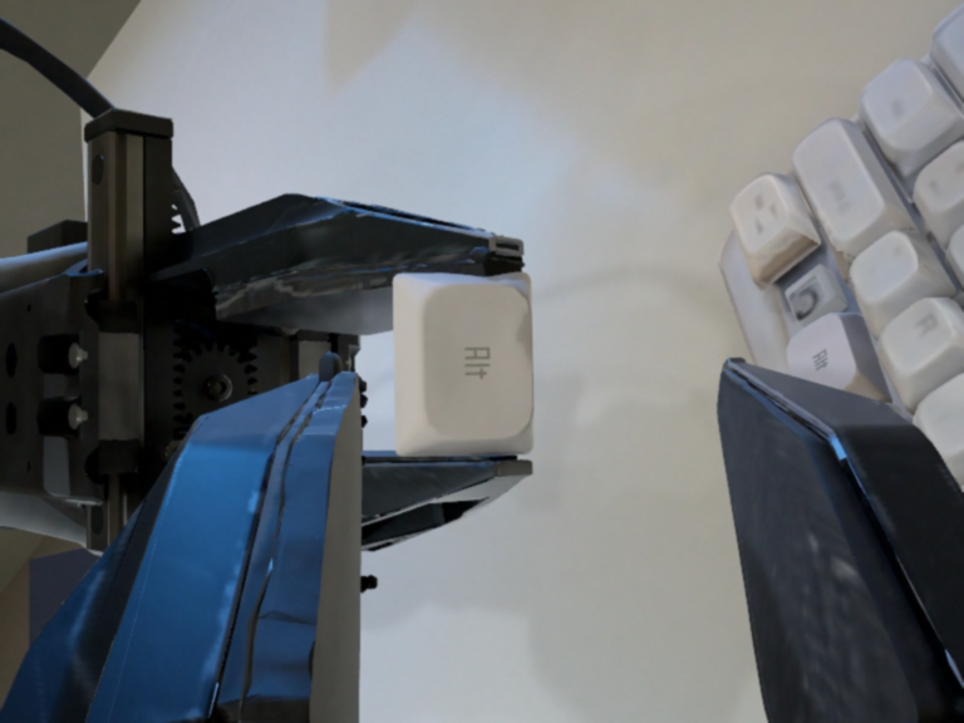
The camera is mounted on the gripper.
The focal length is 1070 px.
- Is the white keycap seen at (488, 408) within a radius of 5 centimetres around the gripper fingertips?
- yes
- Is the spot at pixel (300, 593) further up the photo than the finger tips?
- No.
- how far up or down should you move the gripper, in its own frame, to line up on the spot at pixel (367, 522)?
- The gripper's vertical error to the spot at pixel (367, 522), expressed in its own frame, is 3.4 centimetres down.
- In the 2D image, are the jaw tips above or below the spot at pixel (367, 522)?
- The jaw tips appear above the spot at pixel (367, 522) in the 2D image.
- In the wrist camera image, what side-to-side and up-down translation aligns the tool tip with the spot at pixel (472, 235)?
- Move 0.5 centimetres to the left and 0.1 centimetres up.
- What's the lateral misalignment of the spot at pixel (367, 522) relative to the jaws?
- Around 2.0 centimetres to the left.
